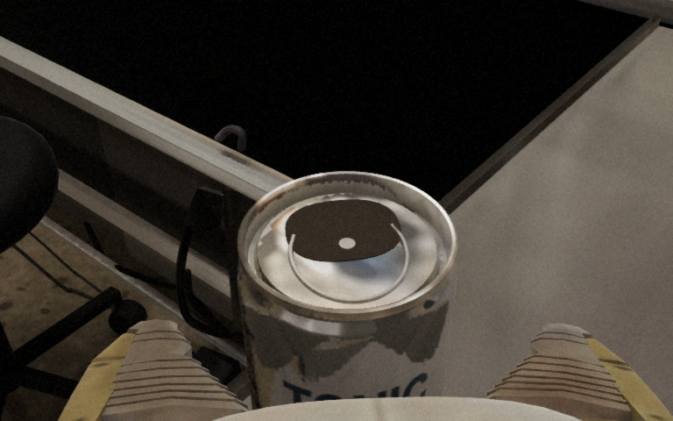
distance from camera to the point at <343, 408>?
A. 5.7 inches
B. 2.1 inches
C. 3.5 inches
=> C
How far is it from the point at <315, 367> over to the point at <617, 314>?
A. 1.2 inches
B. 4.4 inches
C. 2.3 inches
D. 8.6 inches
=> D
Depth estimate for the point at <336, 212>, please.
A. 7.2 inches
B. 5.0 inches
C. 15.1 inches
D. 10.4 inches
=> A
